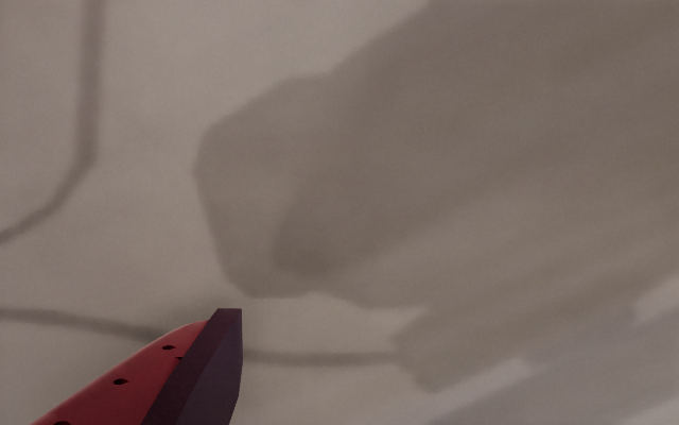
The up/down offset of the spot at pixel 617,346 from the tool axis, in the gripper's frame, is 0.020 meters down.
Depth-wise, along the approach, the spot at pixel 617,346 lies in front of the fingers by 0.032 meters.
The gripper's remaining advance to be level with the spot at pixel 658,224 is 0.022 meters.
